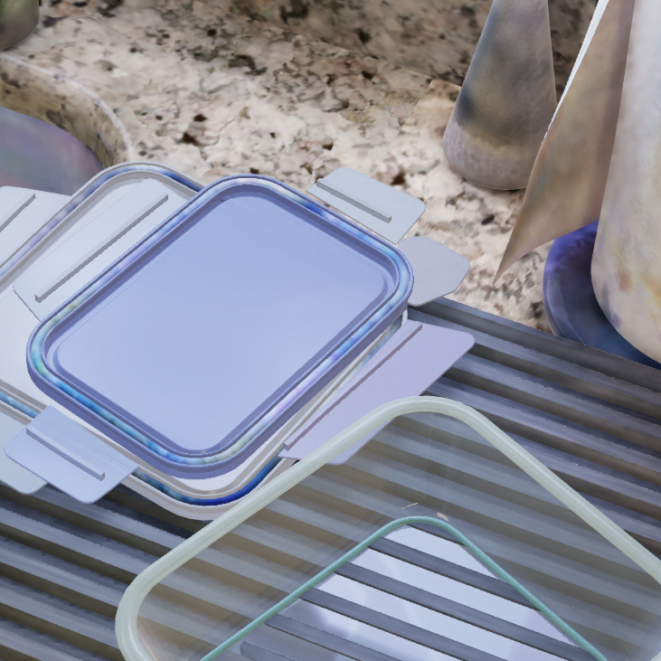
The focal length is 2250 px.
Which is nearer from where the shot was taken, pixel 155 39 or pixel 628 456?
pixel 628 456

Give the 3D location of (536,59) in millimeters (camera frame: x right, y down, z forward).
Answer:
(108, -142, 1183)

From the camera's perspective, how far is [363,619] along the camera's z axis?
101.0 cm

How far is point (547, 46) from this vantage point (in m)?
1.186

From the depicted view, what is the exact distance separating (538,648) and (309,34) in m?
0.452

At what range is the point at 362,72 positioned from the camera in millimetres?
1292

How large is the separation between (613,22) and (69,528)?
0.352 meters

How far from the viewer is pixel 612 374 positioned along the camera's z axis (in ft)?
3.651

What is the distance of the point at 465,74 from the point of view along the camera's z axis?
1.280 m

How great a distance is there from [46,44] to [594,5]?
1.039 feet

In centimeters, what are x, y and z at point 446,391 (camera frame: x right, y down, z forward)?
(5.6, 3.0, 109.9)

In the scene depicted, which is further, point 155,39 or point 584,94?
point 155,39

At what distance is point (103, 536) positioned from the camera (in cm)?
104.6

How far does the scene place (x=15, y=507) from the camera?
105.6 cm

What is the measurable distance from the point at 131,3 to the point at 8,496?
0.381m

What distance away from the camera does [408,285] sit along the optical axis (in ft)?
3.688

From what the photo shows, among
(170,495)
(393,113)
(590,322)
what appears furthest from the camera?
(393,113)

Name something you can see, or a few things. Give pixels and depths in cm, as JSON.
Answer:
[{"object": "glass dish", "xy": [319, 508], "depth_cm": 101.3}, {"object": "blue container lid", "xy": [125, 318], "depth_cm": 110.9}]
